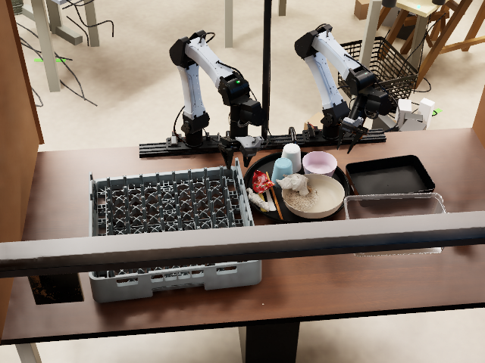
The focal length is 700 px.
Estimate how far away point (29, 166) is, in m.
2.368
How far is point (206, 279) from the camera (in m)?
2.015
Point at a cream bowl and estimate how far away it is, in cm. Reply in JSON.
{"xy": [335, 198], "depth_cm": 231.4}
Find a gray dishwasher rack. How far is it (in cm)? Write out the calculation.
Location: (183, 175)
Edge pixels: (88, 202), (246, 191)
Span in pixels = √((246 − 88)² + (202 − 191)²) = 158 px
True span ≈ 50.4 cm
Depth = focal length × true span / span in pixels = 700 × 50.4 / 158 = 223.3 cm
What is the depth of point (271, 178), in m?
2.390
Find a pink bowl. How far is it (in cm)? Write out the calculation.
Location: (319, 160)
Edge pixels: (302, 161), (337, 165)
Span in pixels = √((337 − 302)² + (165 − 161)²) = 35 px
True span ≈ 12.1 cm
Depth = focal length × true span / span in pixels = 700 × 12.1 / 35 = 242.0 cm
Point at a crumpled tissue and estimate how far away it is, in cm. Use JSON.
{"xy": [262, 205], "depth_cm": 228.4}
